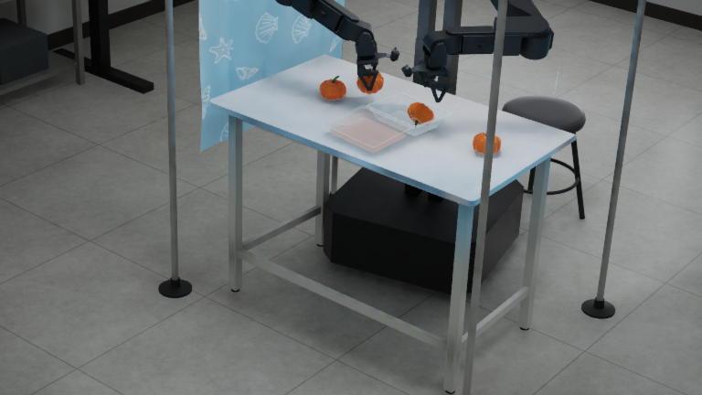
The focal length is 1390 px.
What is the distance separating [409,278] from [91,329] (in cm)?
113.3

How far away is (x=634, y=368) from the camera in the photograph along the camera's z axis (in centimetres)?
462.6

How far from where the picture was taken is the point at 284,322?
15.738 feet

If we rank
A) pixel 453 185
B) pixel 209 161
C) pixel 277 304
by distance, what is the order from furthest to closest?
pixel 209 161 > pixel 277 304 > pixel 453 185

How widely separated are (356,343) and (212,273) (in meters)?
0.676

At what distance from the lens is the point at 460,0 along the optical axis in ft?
15.727

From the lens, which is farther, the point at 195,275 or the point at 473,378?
the point at 195,275

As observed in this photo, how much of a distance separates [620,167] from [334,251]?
3.575 feet

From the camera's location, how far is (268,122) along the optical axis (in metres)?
4.482

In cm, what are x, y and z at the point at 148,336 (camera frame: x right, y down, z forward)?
(-68.4, 47.1, 468.3)

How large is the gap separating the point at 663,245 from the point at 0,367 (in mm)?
2542

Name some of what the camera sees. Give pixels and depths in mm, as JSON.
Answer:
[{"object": "clear plastic box", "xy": [359, 129], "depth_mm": 4439}, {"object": "orange pumpkin", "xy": [330, 89], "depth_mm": 4632}]

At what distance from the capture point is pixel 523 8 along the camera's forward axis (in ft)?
14.348

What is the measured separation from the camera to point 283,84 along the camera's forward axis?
4769 millimetres

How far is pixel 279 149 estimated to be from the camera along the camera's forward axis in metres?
6.022

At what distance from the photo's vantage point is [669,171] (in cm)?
597.9

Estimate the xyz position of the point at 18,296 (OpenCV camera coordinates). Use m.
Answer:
(-1.169, 0.349, 4.877)

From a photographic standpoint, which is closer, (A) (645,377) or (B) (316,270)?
(A) (645,377)
